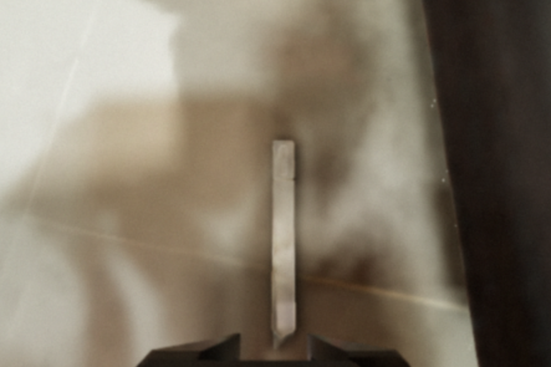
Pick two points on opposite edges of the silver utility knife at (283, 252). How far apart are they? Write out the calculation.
Actual size ≈ 16.3 cm
Edge pixels: (283, 140), (283, 341)
Size in the image = 341 - 140 = 201 px
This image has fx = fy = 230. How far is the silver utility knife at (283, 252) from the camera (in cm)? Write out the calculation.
Depth = focal length × actual size / size in the image = 230 × 16.3 / 201 = 18.7 cm
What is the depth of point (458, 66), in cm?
12.8
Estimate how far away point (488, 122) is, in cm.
11.2
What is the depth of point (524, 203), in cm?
9.9
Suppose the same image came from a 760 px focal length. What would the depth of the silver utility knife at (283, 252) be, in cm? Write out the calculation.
Depth = focal length × actual size / size in the image = 760 × 16.3 / 201 = 61.6 cm
